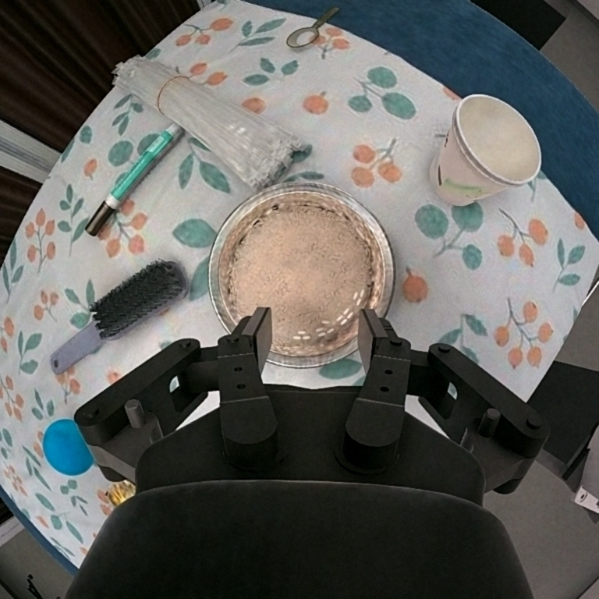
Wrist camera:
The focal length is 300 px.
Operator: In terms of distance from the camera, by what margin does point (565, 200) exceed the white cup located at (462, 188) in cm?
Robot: The depth gap between the white cup located at (462, 188) and the farther point (565, 200) is 3.2 cm.
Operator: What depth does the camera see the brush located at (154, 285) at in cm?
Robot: The distance between the camera and the brush located at (154, 285) comes out to 22.2 cm.
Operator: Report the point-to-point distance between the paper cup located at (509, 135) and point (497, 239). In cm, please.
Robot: The estimated distance from point (497, 239) to the paper cup located at (509, 135) is 9.9 cm.
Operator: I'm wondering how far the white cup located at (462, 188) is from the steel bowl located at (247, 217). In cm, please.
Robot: The estimated distance from the white cup located at (462, 188) to the steel bowl located at (247, 217) is 16.6 cm.
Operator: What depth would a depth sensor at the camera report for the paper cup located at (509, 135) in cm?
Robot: The estimated depth of the paper cup located at (509, 135) from the camera is 17.1 cm.
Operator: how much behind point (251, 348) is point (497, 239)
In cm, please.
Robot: How much farther point (497, 239) is than point (251, 348) from the camera: 11.5 cm.
